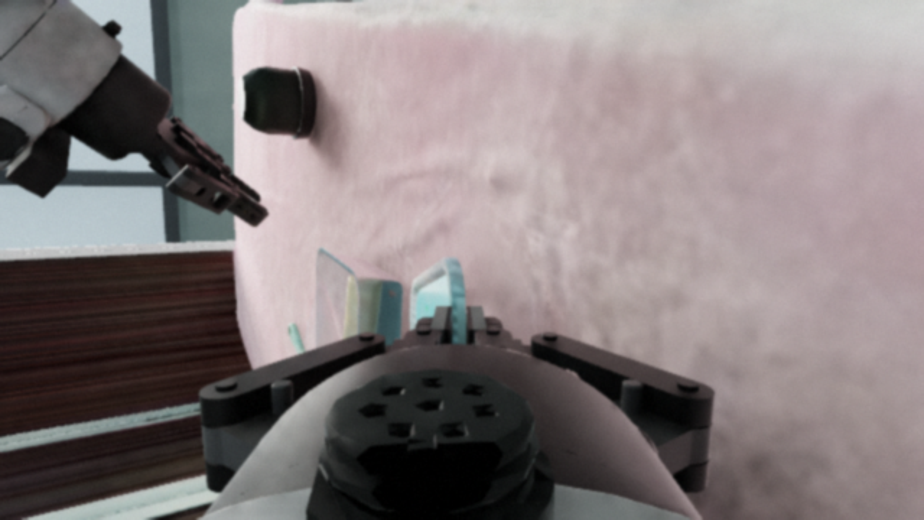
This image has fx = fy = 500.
[request] Please report the distance between the fingertips and the black dice shaker at (x=279, y=100). Use metres. A rough figure will do. Reply in plain English.
[reply] Roughly 0.45 m.
